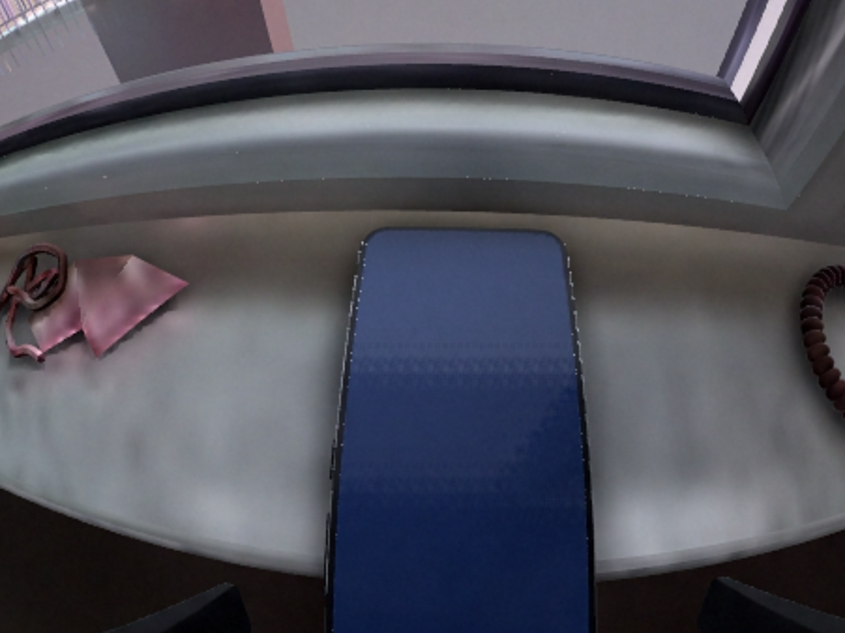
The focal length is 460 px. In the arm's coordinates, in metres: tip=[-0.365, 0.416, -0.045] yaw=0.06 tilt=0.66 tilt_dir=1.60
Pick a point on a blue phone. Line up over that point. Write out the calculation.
Blue phone: at (444, 353)
Spot straight below the gripper: (471, 606)
Offset right in the picture ≈ -0.008 m
Offset up in the picture ≈ 0.074 m
Picture right, in the arm's axes = (cos(yaw), sin(yaw)) = (cos(0.06), sin(0.06)) = (0.998, 0.060)
Picture up, in the arm's axes = (-sin(yaw), cos(yaw)) = (-0.060, 0.998)
Move = offset right * picture right + offset up * picture up = -0.008 * (0.998, 0.060) + 0.074 * (-0.060, 0.998) = (-0.012, 0.073) m
New position = tip + move = (-0.365, 0.416) + (-0.012, 0.073) = (-0.377, 0.489) m
Distance to move = sqrt((-0.012)^2 + 0.073^2) = 0.074 m
Lined up already (within 0.02 m)? 0.074 >= 0.02, so no
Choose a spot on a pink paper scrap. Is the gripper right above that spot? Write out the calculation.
Pink paper scrap: at (87, 304)
Spot straight below the gripper: (471, 606)
Offset right in the picture ≈ -0.161 m
Offset up in the picture ≈ 0.093 m
Picture right, in the arm's axes = (cos(yaw), sin(yaw)) = (cos(0.06), sin(0.06)) = (0.998, 0.060)
Picture up, in the arm's axes = (-sin(yaw), cos(yaw)) = (-0.060, 0.998)
Move = offset right * picture right + offset up * picture up = -0.161 * (0.998, 0.060) + 0.093 * (-0.060, 0.998) = (-0.166, 0.083) m
New position = tip + move = (-0.365, 0.416) + (-0.166, 0.083) = (-0.531, 0.499) m
Distance to move = sqrt((-0.166)^2 + 0.083^2) = 0.186 m
Lined up (within 0.02 m)? 0.186 >= 0.02, so no
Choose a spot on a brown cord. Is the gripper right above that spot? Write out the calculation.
Brown cord: at (27, 259)
Spot straight below the gripper: (471, 606)
Offset right in the picture ≈ -0.214 m
Offset up in the picture ≈ 0.113 m
Picture right, in the arm's axes = (cos(yaw), sin(yaw)) = (cos(0.06), sin(0.06)) = (0.998, 0.060)
Picture up, in the arm's axes = (-sin(yaw), cos(yaw)) = (-0.060, 0.998)
Move = offset right * picture right + offset up * picture up = -0.214 * (0.998, 0.060) + 0.113 * (-0.060, 0.998) = (-0.220, 0.100) m
New position = tip + move = (-0.365, 0.416) + (-0.220, 0.100) = (-0.585, 0.516) m
Distance to move = sqrt((-0.220)^2 + 0.100^2) = 0.242 m
Lined up (within 0.02 m)? 0.242 >= 0.02, so no
